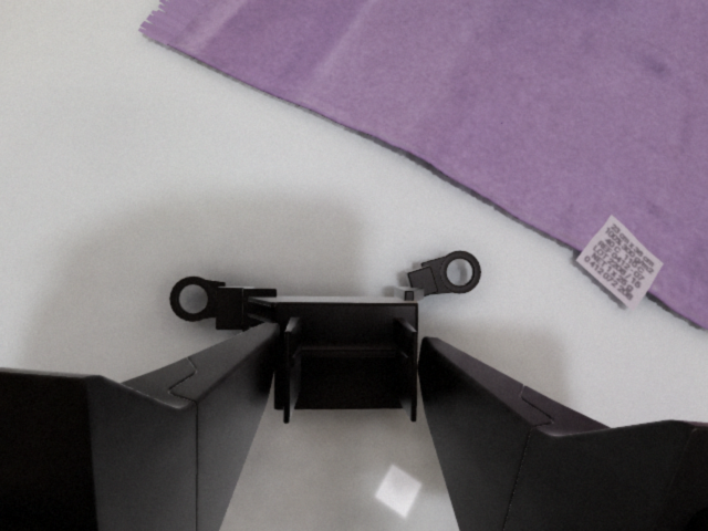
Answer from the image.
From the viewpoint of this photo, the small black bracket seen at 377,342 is 10.9 cm away.
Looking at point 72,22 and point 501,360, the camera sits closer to point 501,360.
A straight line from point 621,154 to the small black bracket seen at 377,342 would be 14.4 cm long.
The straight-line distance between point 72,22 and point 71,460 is 22.6 cm.
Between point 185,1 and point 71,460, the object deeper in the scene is point 185,1.
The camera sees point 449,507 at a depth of 12.9 cm.
